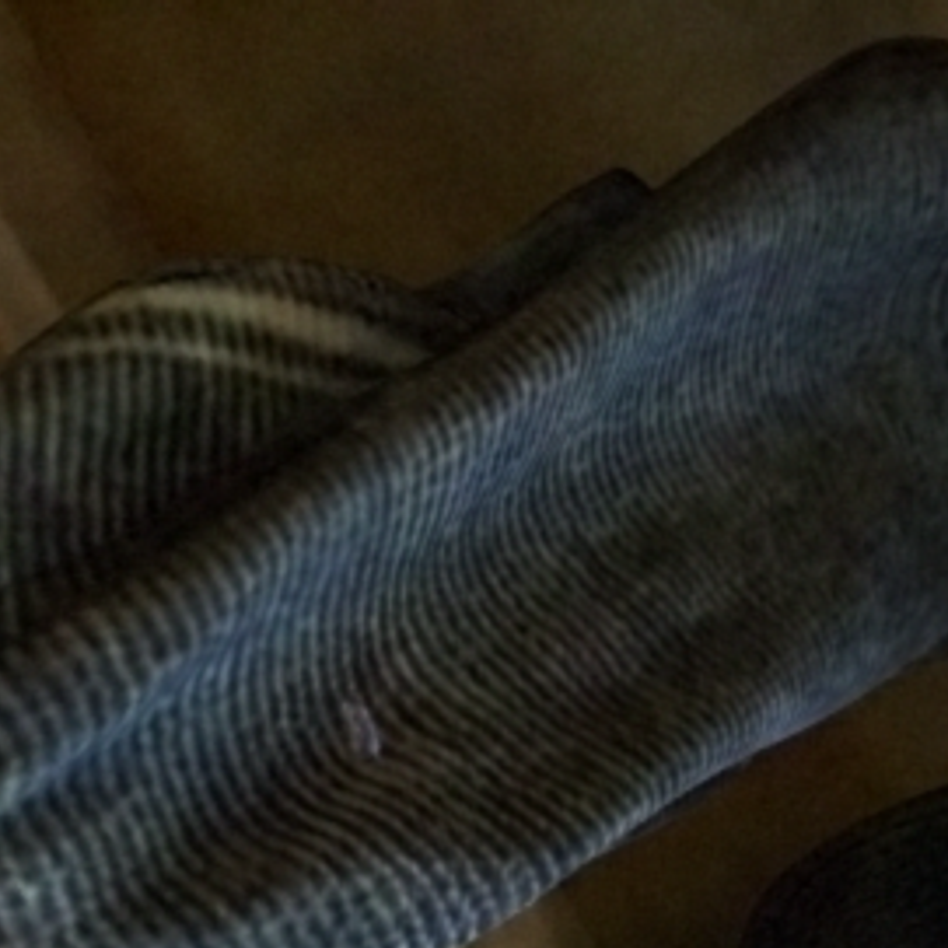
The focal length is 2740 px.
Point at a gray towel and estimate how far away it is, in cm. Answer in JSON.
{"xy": [187, 844], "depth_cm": 40.5}
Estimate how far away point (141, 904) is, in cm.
39.3
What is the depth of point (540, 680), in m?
0.45
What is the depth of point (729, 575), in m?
0.49
